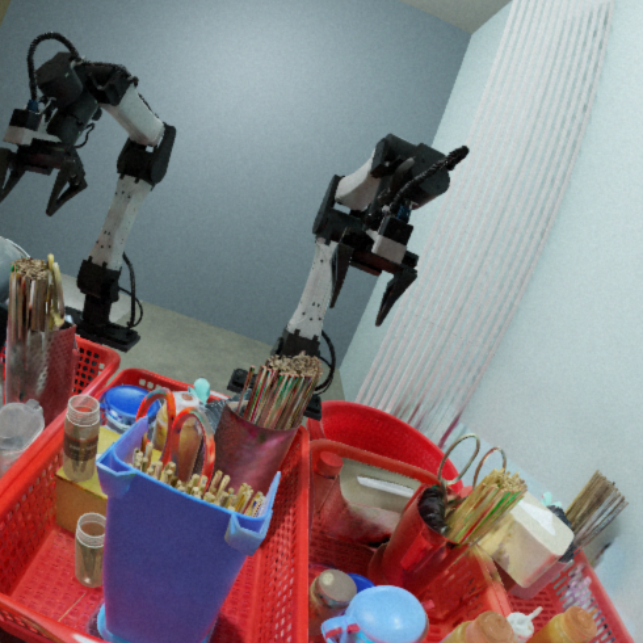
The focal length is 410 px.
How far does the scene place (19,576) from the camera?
298mm

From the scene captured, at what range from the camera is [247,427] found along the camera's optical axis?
1.572 ft

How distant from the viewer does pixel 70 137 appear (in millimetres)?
480

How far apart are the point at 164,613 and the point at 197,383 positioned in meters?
0.372

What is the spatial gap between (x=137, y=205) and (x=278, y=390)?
55.1cm

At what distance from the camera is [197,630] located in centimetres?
26.6

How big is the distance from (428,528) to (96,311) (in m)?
0.749

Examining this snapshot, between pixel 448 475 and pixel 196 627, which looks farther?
pixel 448 475

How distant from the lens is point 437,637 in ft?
1.501

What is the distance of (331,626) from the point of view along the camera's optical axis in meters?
0.342

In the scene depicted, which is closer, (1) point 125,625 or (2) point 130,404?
(1) point 125,625

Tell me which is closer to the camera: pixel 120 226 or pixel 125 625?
pixel 125 625

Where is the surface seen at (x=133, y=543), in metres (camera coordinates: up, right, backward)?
(-0.157, -0.132, -0.239)

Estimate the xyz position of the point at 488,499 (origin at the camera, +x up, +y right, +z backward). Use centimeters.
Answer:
(-20.9, 20.7, -43.6)

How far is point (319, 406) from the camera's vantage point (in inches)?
34.30

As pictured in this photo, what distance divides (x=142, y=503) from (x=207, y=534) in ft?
0.154

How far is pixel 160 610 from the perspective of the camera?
26.2 cm
